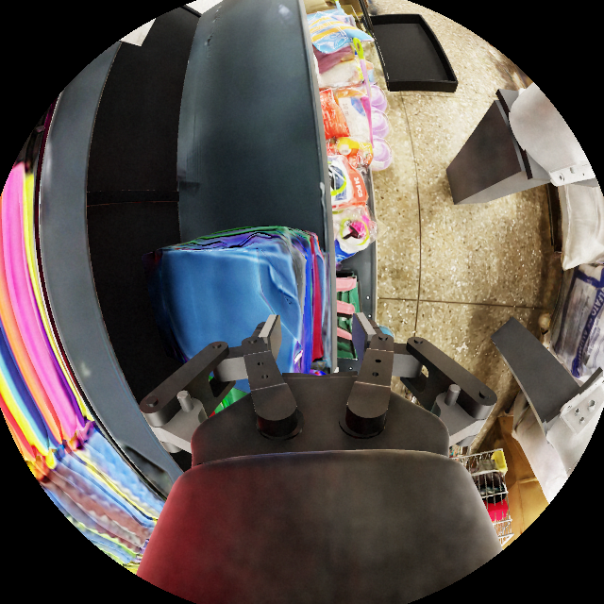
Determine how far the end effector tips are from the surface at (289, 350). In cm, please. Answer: roughly 12.5 centimetres
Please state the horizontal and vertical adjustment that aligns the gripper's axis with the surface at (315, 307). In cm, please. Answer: In the gripper's own frame, pointing the fingers straight at the surface at (315, 307) calls for a shift of 0.4 centimetres to the right and 5.7 centimetres down.
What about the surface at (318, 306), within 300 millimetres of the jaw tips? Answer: Yes.
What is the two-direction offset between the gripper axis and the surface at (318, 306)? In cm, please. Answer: The gripper should go 0.9 centimetres to the right and 5.8 centimetres down.
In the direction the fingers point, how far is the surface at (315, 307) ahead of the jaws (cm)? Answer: 20.7 centimetres or so.
